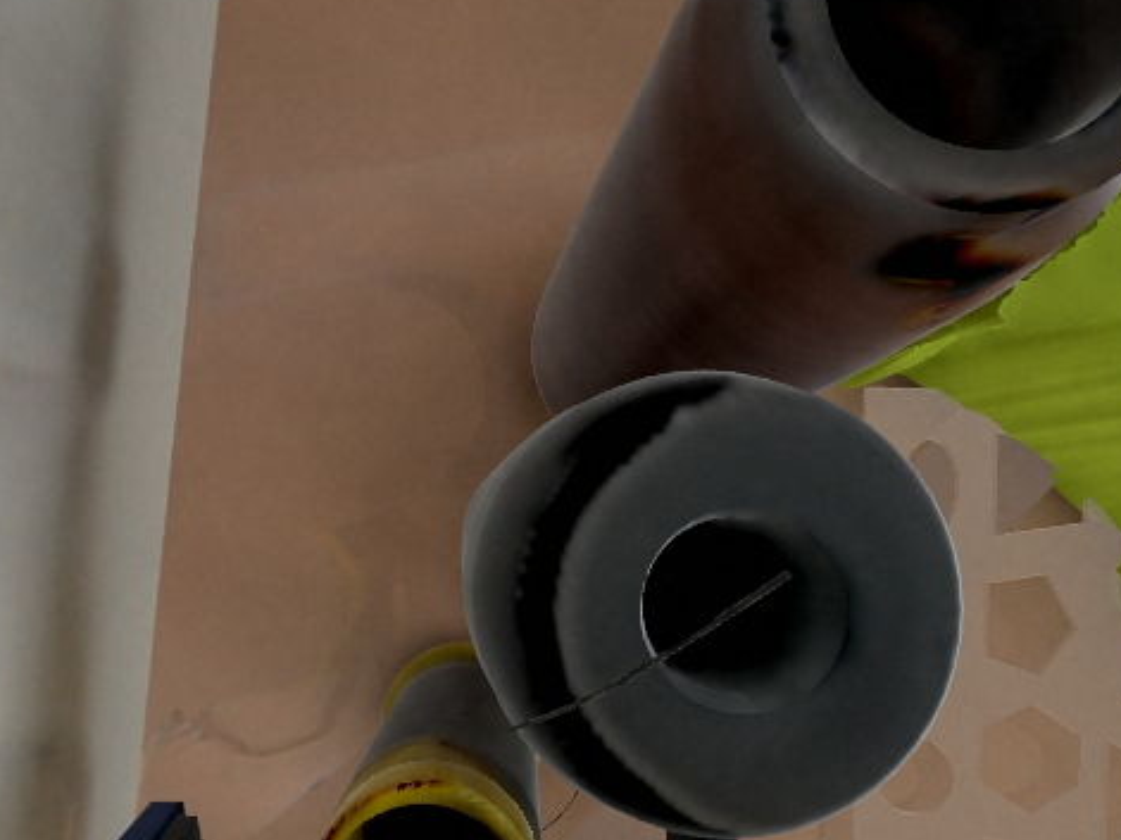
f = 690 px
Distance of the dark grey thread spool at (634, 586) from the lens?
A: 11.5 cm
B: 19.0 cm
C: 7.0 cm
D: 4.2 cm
D: 4.2 cm
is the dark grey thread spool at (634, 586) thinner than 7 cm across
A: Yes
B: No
A: Yes
